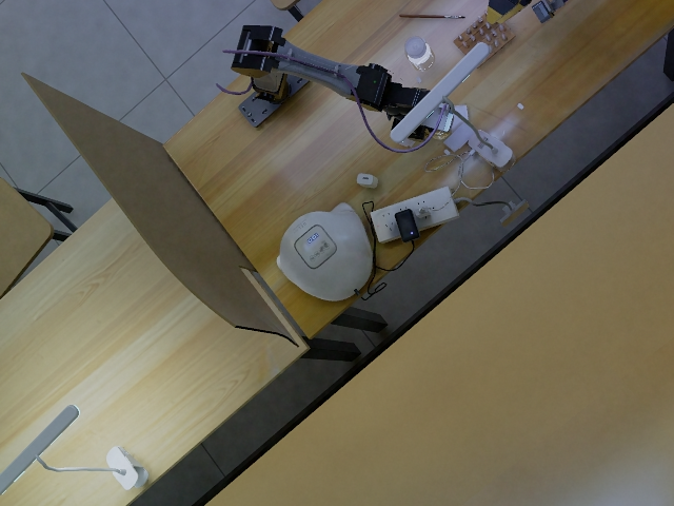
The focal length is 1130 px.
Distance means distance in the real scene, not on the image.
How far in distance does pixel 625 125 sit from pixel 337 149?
1.009 metres

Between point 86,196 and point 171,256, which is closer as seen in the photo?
point 171,256

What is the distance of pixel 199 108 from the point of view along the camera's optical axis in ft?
11.598

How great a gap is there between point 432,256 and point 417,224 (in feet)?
2.560

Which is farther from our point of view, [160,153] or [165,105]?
[165,105]

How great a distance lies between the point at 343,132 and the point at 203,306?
20.63 inches

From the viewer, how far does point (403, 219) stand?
2508mm

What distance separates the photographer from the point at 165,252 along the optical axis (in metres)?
2.094

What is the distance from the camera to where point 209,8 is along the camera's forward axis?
3.564 meters

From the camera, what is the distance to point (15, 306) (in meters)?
2.783

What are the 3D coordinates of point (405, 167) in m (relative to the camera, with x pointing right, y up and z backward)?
(0.158, 0.196, -2.586)

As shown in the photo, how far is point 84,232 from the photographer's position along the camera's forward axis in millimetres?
2759

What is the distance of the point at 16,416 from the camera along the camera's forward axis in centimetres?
275.1

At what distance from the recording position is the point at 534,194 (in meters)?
3.253

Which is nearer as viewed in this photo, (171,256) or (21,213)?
(171,256)

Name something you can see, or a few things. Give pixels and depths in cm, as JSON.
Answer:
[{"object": "white uv nail lamp", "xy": [317, 248], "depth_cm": 250.7}, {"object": "white desk lamp", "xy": [486, 142], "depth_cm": 243.8}, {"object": "black power adapter", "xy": [405, 221], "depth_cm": 250.6}]

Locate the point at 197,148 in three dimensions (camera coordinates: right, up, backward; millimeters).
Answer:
(-335, 252, -2716)

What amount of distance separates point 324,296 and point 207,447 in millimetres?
1044
